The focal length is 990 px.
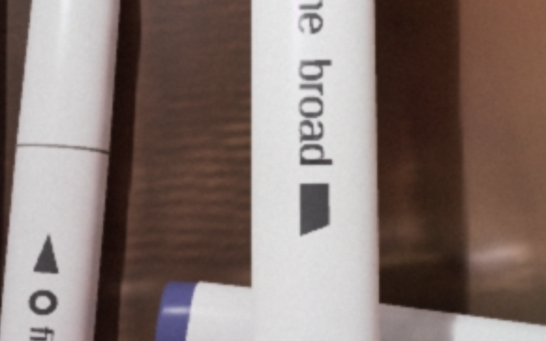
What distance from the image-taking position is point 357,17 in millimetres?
121

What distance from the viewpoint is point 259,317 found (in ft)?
0.39

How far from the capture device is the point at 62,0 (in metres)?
0.17

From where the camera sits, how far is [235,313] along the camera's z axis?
16.7cm

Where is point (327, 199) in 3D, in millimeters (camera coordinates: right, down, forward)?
(6, 3, 117)

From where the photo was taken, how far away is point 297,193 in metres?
0.12

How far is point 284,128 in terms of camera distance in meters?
0.12

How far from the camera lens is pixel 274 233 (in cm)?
11.8

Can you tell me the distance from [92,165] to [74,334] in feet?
0.10

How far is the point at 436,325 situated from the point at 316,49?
0.216 ft

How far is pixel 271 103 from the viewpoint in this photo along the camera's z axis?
0.12 m

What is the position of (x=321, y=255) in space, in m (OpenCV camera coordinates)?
(0.006, 0.010, 0.117)

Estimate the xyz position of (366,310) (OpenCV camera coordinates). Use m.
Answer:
(0.011, 0.017, 0.118)

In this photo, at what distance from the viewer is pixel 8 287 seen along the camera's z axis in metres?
0.17
